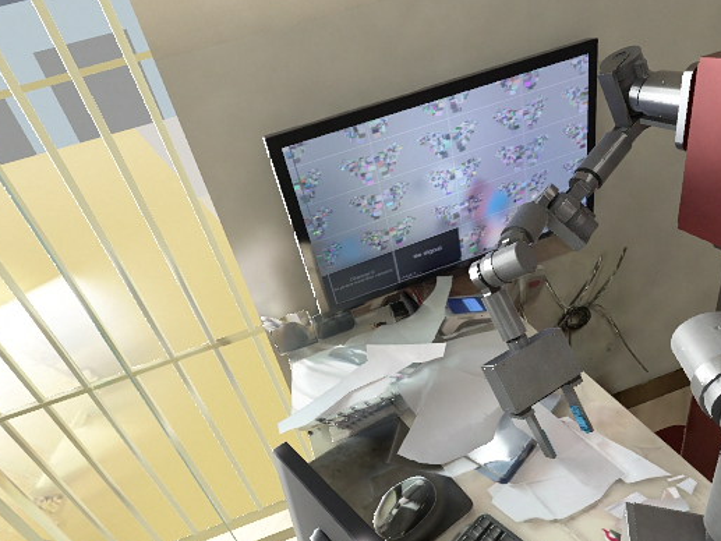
**Question:** depth of the flat white paper offcut @ x=541, y=481
Report lengths in millimetres. Digits only.
**Answer:** 735

**Question:** When you look at this photo, can you tell me which of the two, the black monitor @ x=304, y=498 or the white paper sheet @ x=462, y=402, is positioned farther away from the camera that took it?
**Answer:** white paper sheet

**Question:** Let me know the depth of the surface at x=400, y=326. Report lengths in millimetres. Digits only.
**Answer:** 1115

**Question:** I want to know how far the black monitor @ x=304, y=498 is from the white paper sheet @ x=462, y=402. Report lengths in millimetres. Digits only.
**Answer:** 496

**Question:** Determine whether the surface at x=306, y=212 is located at a distance greater than 2000 mm from the camera. Write 1 for yes and 0 for no.
**Answer:** 0

**Question:** The flat white paper offcut @ x=541, y=481 is how far from the surface at x=400, y=326? Report lengths in millimetres. Digits only.
**Answer:** 469

